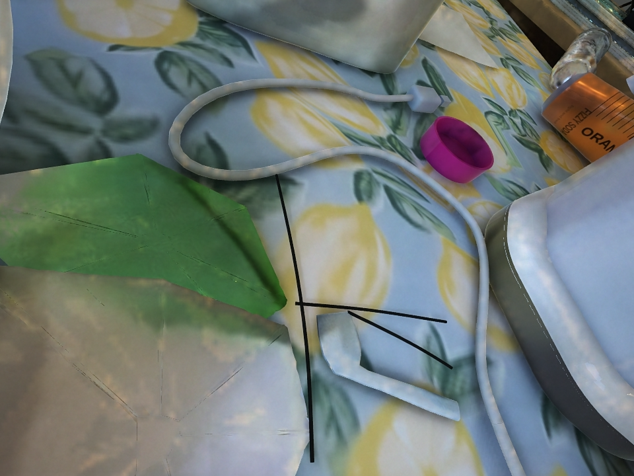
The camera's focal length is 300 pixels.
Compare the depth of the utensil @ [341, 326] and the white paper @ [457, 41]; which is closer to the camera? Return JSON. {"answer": "utensil"}
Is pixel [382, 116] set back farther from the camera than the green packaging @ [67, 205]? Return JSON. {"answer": true}
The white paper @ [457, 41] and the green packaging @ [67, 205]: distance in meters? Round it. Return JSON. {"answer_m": 0.44}
